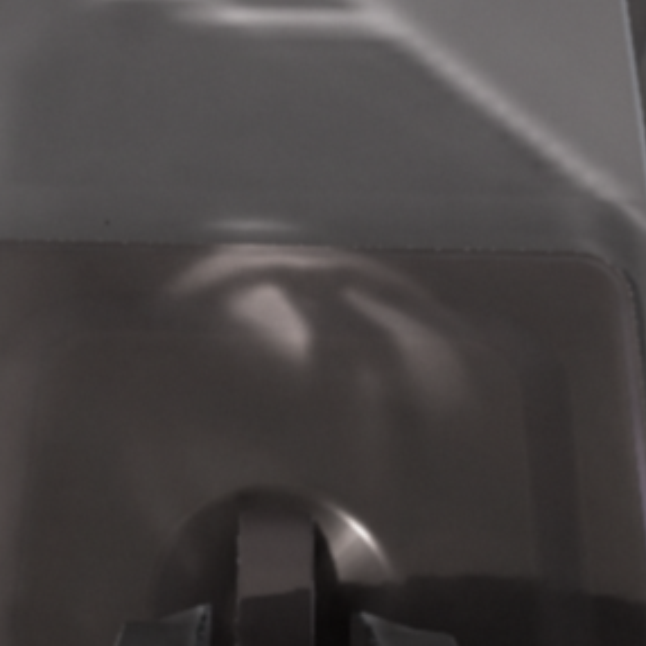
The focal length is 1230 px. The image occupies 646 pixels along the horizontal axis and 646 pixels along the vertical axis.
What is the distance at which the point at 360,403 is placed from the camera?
0.265 meters

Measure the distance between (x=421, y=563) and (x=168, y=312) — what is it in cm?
7.7

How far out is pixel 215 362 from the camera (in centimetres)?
26.6

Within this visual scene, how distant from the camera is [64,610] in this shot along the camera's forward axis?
240 millimetres

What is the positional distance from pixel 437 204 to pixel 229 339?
6.6 centimetres

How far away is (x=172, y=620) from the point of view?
20.4 centimetres

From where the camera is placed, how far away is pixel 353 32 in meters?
0.323

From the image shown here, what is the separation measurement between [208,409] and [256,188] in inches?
2.56

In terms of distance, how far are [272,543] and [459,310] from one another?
2.74 inches

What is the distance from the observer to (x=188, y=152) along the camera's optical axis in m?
0.304

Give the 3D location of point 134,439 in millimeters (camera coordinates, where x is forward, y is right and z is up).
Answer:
(257, -40, -25)

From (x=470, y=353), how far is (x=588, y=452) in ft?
0.105

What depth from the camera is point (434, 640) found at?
0.647ft

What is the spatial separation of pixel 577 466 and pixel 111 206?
0.403ft

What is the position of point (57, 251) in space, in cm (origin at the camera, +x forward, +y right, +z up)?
(28.1, -6.1, 1.7)

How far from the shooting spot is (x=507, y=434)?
0.264 m

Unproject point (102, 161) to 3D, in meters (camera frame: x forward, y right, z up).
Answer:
(0.301, -0.054, 0.040)

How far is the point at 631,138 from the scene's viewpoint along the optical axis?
0.314 meters
